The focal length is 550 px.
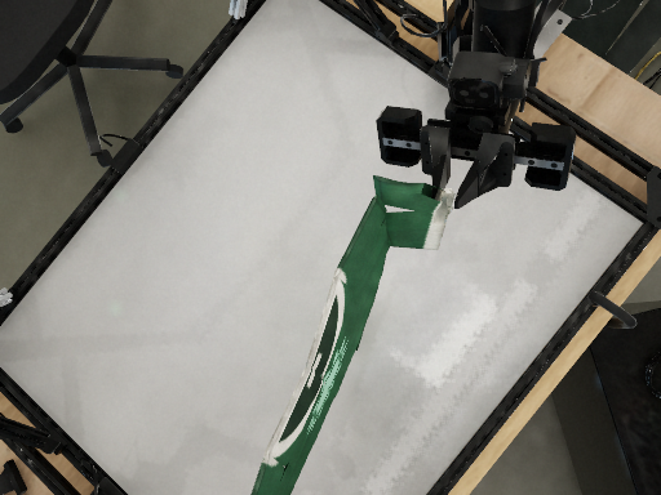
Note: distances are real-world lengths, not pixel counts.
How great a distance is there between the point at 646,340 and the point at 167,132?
0.968 m

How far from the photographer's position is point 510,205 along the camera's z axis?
868mm

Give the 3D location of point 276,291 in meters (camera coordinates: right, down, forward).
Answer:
(-0.088, 0.073, 0.903)

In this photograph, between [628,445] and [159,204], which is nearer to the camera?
[159,204]

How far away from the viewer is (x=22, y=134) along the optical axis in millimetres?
1887

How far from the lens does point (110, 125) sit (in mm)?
1844

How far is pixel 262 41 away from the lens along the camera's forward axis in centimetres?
96.6

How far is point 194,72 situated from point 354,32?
0.941 ft

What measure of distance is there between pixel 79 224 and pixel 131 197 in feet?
0.341

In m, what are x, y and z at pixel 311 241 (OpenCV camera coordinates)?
(-0.031, -0.010, 0.906)

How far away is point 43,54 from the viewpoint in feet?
4.525

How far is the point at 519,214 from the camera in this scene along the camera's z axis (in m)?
0.864

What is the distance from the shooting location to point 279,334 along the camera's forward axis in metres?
0.894

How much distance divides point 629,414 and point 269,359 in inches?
27.11

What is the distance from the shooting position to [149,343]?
923 mm

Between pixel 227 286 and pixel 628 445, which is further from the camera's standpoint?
pixel 628 445

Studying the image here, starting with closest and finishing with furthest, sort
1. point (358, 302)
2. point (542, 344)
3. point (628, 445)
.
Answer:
point (358, 302) → point (542, 344) → point (628, 445)

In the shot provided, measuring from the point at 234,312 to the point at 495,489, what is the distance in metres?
1.038

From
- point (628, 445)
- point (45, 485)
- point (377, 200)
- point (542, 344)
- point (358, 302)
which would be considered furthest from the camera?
point (628, 445)

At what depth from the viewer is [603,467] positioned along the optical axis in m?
1.193

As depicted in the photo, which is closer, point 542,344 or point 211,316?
point 542,344

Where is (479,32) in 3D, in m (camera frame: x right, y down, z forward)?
(0.145, -0.209, 0.536)

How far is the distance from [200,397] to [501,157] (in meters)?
0.628
